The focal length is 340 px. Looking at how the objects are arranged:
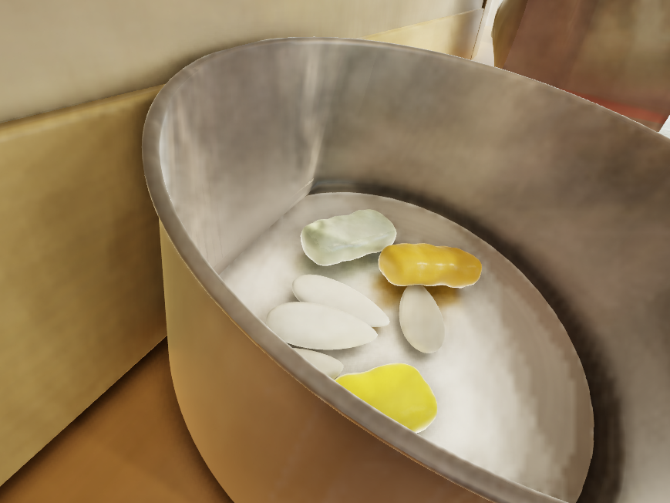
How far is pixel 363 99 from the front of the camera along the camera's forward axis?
0.275 ft

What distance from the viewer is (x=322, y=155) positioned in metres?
0.093

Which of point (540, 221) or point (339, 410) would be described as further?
point (540, 221)

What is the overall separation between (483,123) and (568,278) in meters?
0.043

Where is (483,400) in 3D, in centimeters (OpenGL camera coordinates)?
(2.7, -2.7, -6.6)

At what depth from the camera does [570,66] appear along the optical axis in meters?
0.209

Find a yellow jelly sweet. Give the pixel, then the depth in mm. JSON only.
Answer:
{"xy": [430, 265], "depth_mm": 74}

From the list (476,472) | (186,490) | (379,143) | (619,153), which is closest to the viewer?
(476,472)

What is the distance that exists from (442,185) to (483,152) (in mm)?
15

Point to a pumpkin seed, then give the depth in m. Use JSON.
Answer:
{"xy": [321, 332], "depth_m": 0.063}

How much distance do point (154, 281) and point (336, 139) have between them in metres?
0.057

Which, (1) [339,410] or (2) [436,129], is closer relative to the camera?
(1) [339,410]

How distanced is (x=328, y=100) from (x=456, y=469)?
0.255 ft

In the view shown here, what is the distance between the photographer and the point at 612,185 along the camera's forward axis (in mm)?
73

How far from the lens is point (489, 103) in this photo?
82mm

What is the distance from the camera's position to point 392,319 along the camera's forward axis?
7.4 cm

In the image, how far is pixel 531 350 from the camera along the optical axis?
0.251ft

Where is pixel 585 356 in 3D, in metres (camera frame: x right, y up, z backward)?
(0.054, -0.022, -0.078)

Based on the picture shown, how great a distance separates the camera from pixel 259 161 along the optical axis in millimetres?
71
